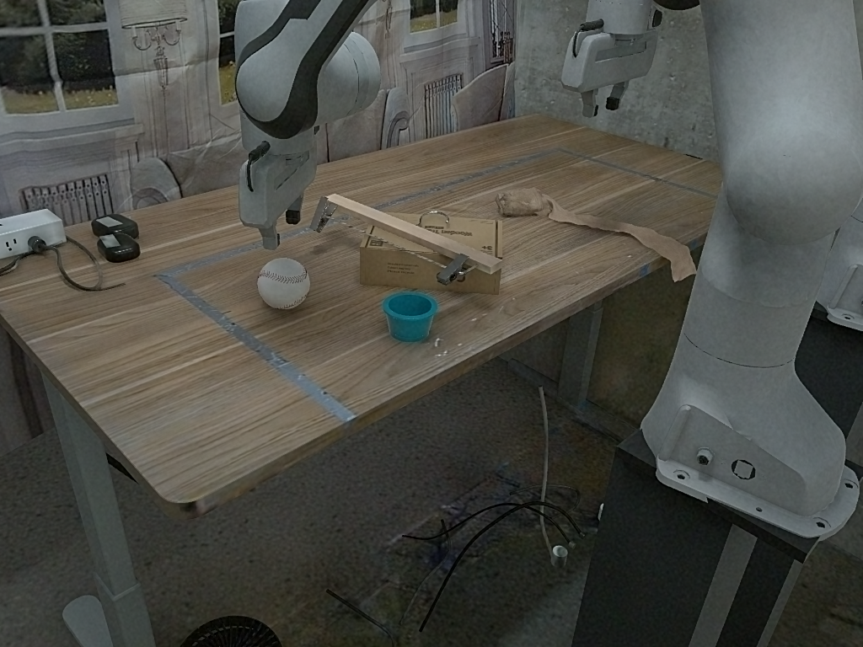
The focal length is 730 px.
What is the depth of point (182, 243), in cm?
120.9
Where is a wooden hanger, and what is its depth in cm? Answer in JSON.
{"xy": [392, 227], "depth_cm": 111.8}
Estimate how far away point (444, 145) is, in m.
1.748
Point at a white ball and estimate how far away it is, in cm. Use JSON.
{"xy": [289, 282], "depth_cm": 99.4}
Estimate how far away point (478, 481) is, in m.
1.958
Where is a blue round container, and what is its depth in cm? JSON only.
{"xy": [410, 305], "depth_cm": 101.1}
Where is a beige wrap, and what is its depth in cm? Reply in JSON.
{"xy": [526, 205], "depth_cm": 136.5}
